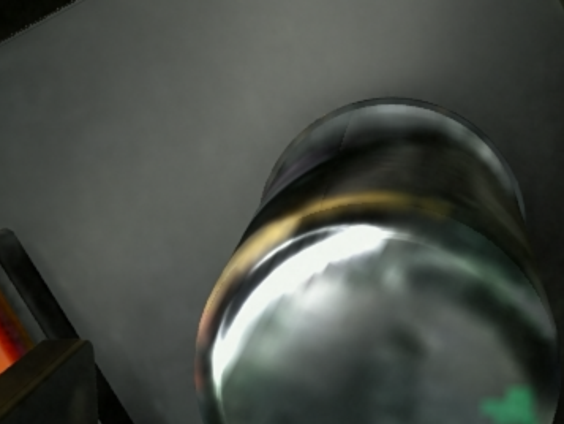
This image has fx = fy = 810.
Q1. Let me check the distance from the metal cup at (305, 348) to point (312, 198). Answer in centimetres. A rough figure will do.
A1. 2cm.

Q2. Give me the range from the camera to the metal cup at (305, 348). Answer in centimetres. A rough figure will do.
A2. 11cm.

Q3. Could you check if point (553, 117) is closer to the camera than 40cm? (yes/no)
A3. Yes.

